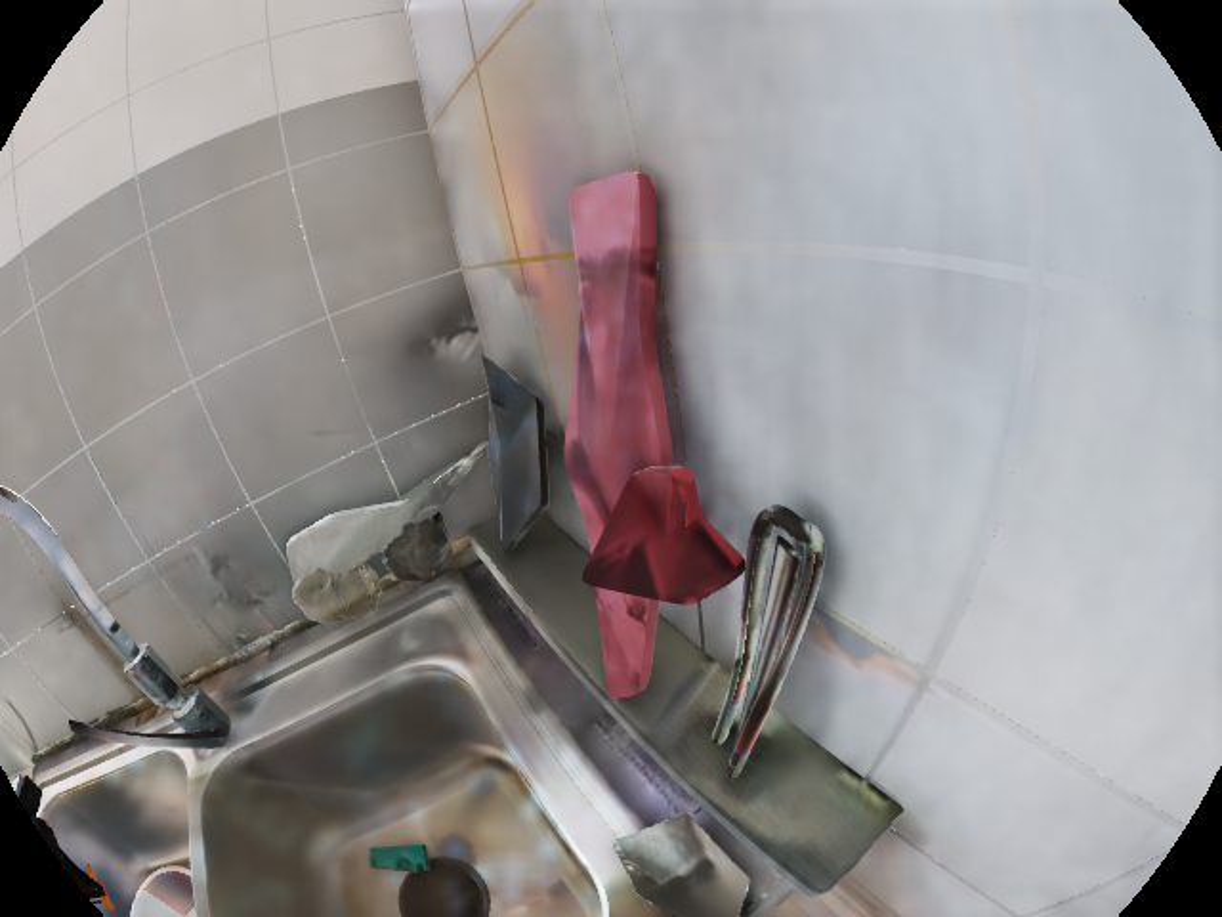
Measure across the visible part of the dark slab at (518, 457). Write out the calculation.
True size ≈ 13.2 cm
Edge pixels: (512, 376), (524, 534)
Size in the image = √((524 - 512)² + (534 - 376)²) = 158 px
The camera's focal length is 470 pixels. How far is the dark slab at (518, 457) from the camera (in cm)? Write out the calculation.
Distance from the camera = focal length × true size / size in the image = 470 × 13.2 / 158 = 39.3 cm
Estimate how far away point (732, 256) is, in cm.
15.0
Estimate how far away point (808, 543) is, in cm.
16.0
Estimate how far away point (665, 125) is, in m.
0.143
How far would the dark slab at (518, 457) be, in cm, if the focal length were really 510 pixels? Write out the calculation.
Distance from the camera = focal length × true size / size in the image = 510 × 13.2 / 158 = 42.6 cm
